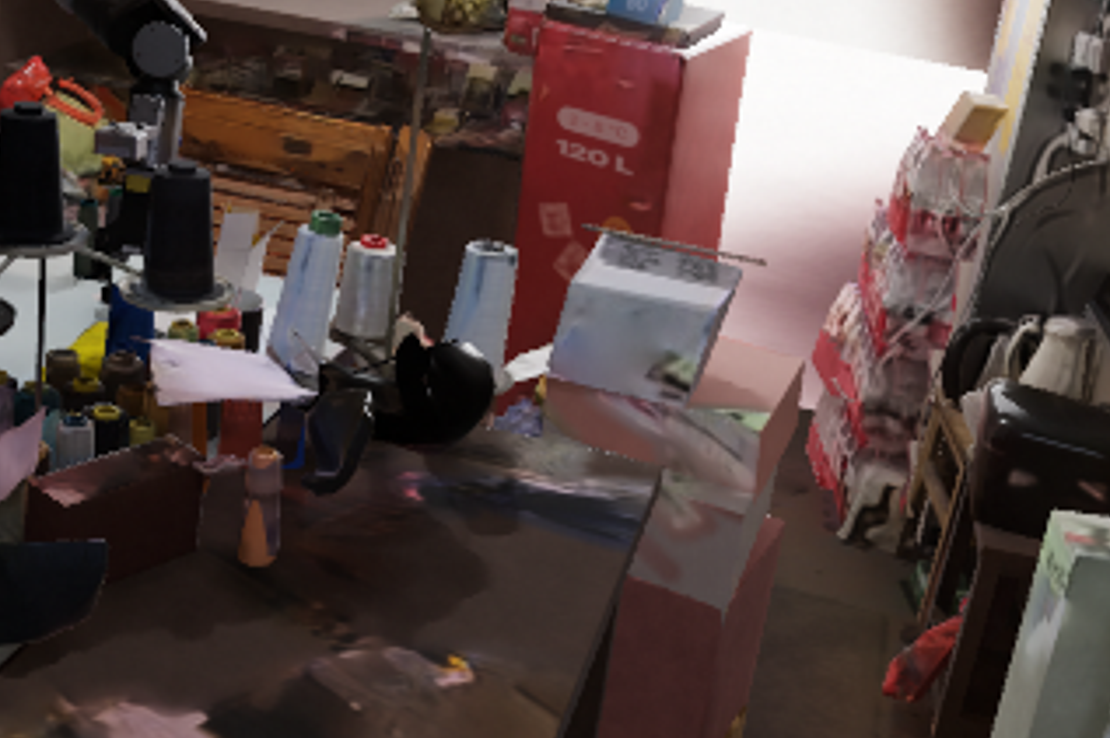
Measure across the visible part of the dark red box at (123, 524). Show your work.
Physical size: about 11.4 cm
Opposite edges: (101, 456), (140, 573)
Size in pixels = sqrt((140 - 101)^2 + (573 - 456)^2) = 123 px
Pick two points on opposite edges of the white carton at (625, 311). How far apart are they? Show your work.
Physical size: about 19.0 cm
Opposite edges: (567, 297), (717, 333)
Size in pixels = sqrt((717 - 567)^2 + (333 - 297)^2) = 154 px
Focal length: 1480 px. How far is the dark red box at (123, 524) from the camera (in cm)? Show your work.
Distance from the camera = focal length * physical size / size in pixels = 1480 * 11.4 / 123 = 137.2 cm
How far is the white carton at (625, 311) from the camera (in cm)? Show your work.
Distance from the camera = focal length * physical size / size in pixels = 1480 * 19.0 / 154 = 182.6 cm
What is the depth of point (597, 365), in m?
1.835
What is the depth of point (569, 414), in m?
1.886
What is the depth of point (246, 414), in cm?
155.6
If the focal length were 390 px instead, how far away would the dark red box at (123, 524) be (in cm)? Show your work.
Distance from the camera = focal length * physical size / size in pixels = 390 * 11.4 / 123 = 36.1 cm
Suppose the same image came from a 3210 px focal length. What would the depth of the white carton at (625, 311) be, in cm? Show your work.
Distance from the camera = focal length * physical size / size in pixels = 3210 * 19.0 / 154 = 396.0 cm
